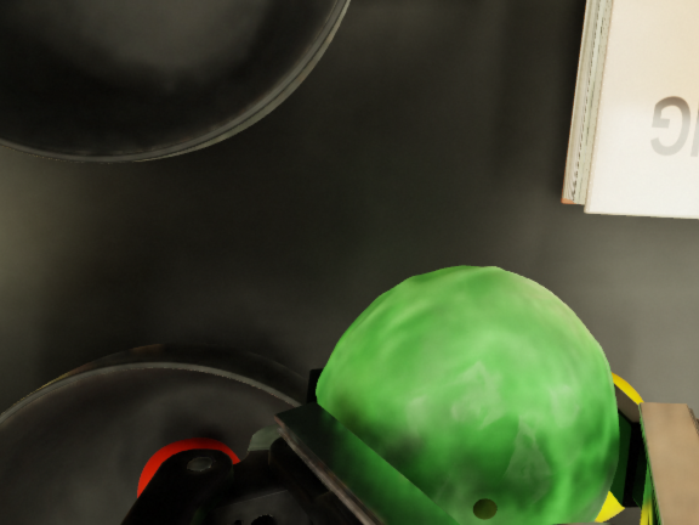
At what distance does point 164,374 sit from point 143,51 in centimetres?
13.6

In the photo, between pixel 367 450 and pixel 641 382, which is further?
pixel 641 382

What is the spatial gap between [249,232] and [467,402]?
0.533 feet

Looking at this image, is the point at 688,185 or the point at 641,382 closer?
the point at 688,185

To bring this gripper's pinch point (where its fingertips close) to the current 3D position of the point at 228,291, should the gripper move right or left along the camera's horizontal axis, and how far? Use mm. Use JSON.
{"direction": "left", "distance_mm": 83}

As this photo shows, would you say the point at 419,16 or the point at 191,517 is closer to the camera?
the point at 191,517

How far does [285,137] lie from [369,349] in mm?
144

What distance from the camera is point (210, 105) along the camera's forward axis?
0.225m

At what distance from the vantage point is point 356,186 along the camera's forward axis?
249 millimetres

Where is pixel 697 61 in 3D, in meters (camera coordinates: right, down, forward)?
(0.124, -0.072, 0.200)

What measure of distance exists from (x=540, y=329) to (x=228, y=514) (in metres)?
0.072

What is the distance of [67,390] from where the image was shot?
226 mm

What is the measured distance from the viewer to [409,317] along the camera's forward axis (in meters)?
0.123

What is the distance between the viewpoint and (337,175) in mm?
248

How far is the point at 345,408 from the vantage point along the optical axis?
0.123 m

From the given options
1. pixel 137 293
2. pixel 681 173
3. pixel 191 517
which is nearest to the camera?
pixel 191 517

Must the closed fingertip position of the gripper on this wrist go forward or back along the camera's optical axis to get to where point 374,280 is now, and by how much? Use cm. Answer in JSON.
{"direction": "forward", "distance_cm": 8.7}

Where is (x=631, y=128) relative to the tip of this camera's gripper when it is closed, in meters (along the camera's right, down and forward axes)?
(0.074, -0.086, 0.033)

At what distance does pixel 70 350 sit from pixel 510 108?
22.4 cm

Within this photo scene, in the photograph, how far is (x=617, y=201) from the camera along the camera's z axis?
8.21 inches

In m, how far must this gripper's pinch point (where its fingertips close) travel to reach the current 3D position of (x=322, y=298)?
0.100

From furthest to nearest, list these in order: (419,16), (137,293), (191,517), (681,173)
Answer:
(137,293)
(419,16)
(681,173)
(191,517)

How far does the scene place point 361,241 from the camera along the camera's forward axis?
254 millimetres

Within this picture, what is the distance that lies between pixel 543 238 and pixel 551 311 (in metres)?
0.138

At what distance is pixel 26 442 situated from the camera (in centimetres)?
23.3

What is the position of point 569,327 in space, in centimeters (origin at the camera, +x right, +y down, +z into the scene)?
(4.9, 1.4, 12.5)

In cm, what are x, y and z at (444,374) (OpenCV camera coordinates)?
(1.9, 2.2, 11.3)
